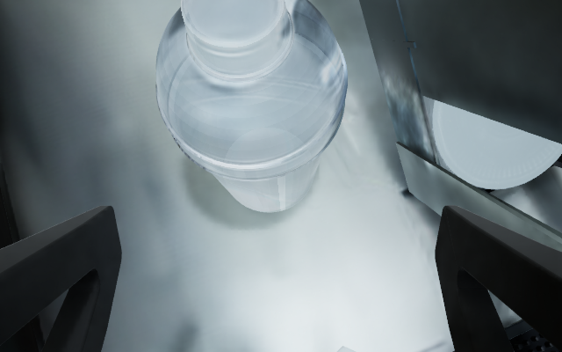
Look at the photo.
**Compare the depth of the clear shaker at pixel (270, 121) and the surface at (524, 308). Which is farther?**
the clear shaker at pixel (270, 121)

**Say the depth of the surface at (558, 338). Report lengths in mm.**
70 millimetres

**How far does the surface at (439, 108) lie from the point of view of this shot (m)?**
0.295 metres

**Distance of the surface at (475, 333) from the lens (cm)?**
10.0 centimetres

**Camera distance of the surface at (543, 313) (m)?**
0.074 metres

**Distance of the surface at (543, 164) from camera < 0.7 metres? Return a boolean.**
true

